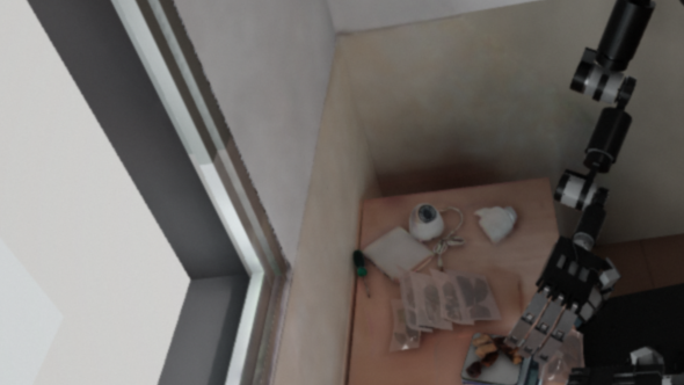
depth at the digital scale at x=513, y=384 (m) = 1.48
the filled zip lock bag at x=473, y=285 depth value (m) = 1.70
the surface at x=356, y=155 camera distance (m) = 2.12
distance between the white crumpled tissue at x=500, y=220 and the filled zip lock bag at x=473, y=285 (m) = 0.23
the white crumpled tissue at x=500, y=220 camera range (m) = 1.85
